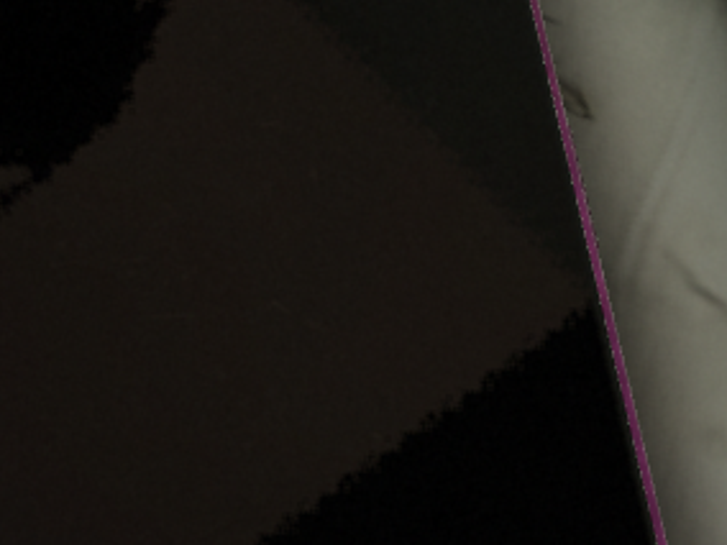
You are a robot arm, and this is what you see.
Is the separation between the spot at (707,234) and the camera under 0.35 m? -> yes
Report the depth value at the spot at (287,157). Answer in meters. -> 0.202
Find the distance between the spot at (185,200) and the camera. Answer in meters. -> 0.200
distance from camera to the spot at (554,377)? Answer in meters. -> 0.187
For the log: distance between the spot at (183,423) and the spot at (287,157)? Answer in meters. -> 0.032
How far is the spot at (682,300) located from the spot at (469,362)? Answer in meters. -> 0.028
